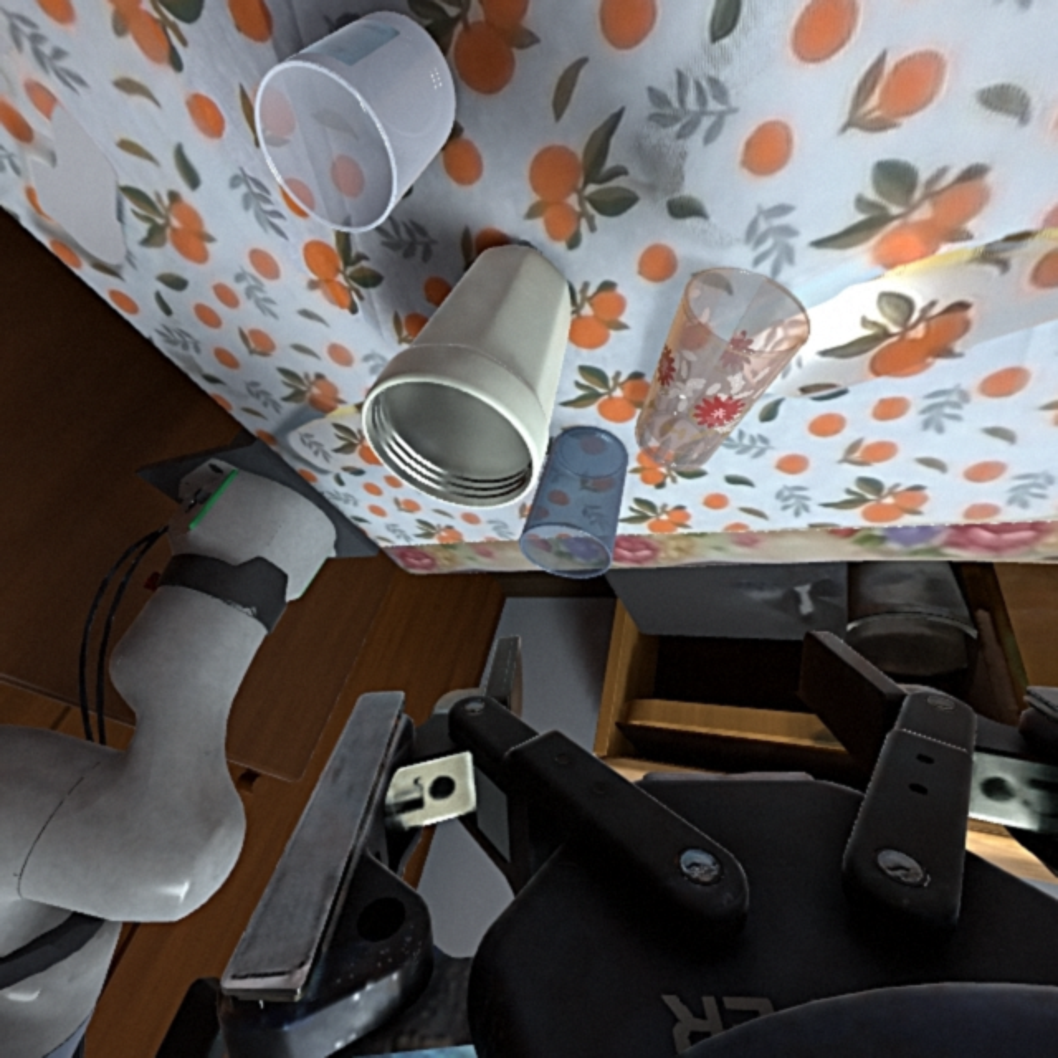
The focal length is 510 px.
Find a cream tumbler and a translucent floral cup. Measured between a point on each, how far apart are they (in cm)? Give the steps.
Cream tumbler: pixel (432, 404), depth ≈ 29.2 cm
Translucent floral cup: pixel (748, 329), depth ≈ 29.5 cm
Offset in the image plane ≈ 18.6 cm
Depth offset = 29.5 − 29.2 = 0.3 cm
Distance = √(offset in the image plane² + depth offset²) = √(18.6² + 0.3²) = 18.6 cm
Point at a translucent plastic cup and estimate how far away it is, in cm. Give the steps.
Position in the image: (328, 139)
Edges: (273, 175), (450, 75)
Apparent span = √((450 − 273)² + (175 − 75)²) = 203 px
Real span ≈ 9.1 cm
Distance = focal length × real span / apparent span = 510 × 9.1 / 203 = 22.9 cm
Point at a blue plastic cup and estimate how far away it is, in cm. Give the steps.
Position in the image: (564, 538)
Edges: (561, 575), (586, 426)
Apparent span = √((586 − 561)² + (575 − 426)²) = 151 px
Real span ≈ 11.4 cm
Distance = focal length × real span / apparent span = 510 × 11.4 / 151 = 38.5 cm
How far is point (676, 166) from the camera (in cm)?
24.3
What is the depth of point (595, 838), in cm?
7.3
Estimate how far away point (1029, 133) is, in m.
0.205
